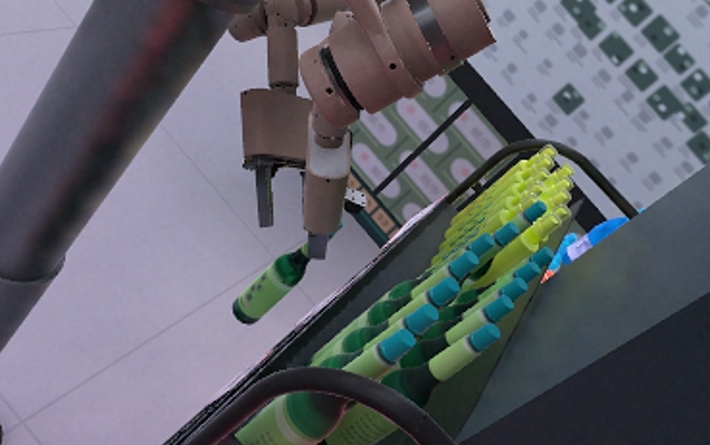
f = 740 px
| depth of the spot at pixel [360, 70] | 0.55 m. |
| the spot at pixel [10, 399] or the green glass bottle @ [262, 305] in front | The green glass bottle @ [262, 305]. |
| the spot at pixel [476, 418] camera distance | 0.64 m. |
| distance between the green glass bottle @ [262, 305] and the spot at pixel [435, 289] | 0.51 m. |
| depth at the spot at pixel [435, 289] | 0.65 m. |
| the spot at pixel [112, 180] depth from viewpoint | 1.11 m. |
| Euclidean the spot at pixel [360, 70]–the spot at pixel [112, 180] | 0.68 m. |
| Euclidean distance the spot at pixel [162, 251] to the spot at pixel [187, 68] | 1.71 m. |
